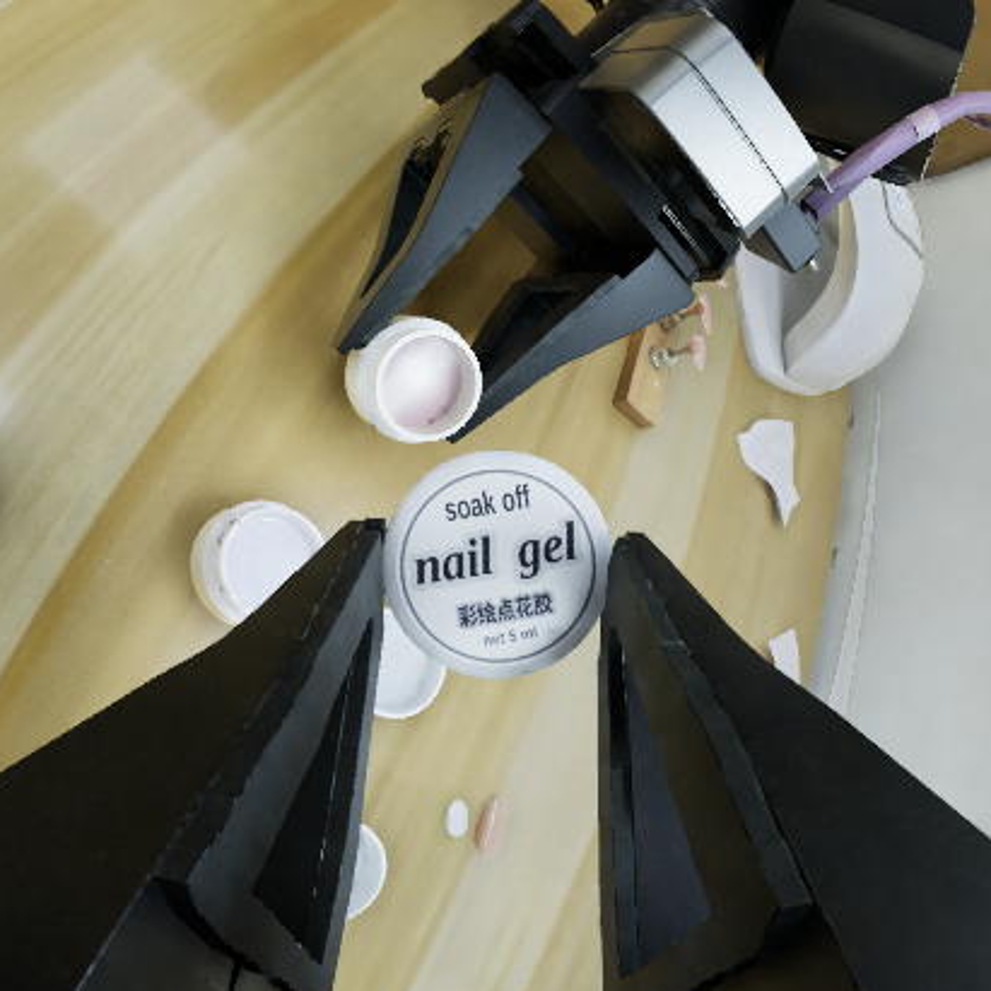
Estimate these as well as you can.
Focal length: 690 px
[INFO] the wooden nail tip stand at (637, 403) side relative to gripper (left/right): right
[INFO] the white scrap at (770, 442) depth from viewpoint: 14 in
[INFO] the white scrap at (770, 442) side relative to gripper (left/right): right
